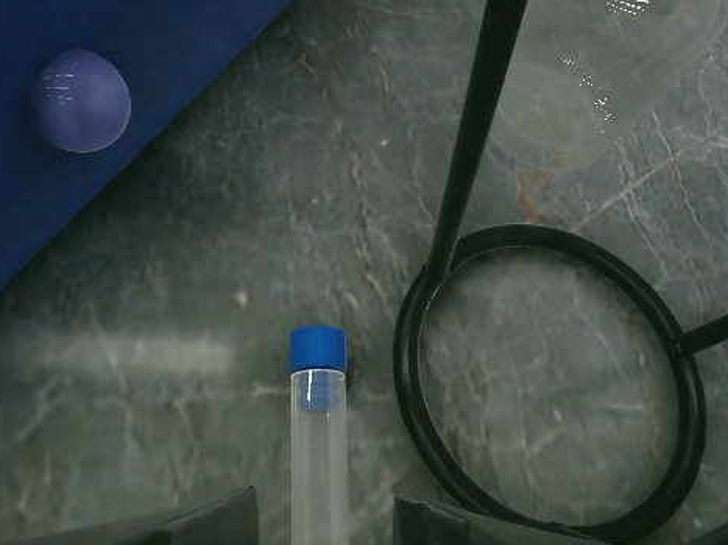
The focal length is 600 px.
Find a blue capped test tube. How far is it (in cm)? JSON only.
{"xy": [331, 516], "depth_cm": 11.8}
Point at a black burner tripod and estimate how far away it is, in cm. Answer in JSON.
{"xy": [688, 460], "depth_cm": 14.5}
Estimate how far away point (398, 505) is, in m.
0.09
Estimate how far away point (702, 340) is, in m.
0.15
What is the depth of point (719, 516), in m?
0.15
